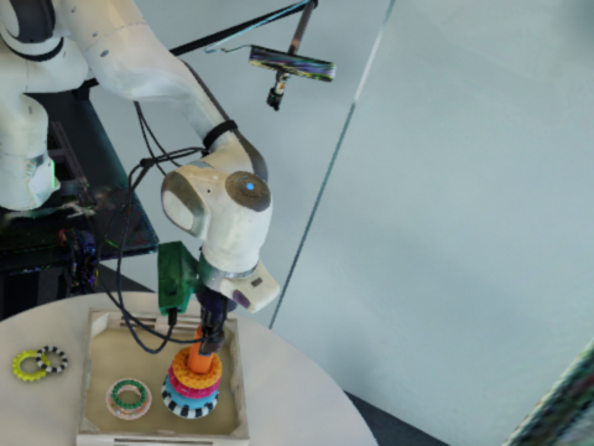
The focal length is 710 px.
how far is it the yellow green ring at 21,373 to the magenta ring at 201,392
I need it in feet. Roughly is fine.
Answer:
1 foot
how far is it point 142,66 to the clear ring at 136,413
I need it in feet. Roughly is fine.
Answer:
2 feet
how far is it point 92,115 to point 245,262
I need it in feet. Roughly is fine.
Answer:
4 feet
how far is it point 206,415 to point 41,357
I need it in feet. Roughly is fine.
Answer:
1 foot
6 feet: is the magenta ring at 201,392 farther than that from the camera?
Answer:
No
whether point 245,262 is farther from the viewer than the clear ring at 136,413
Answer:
No
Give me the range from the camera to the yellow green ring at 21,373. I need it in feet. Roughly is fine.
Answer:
4 feet
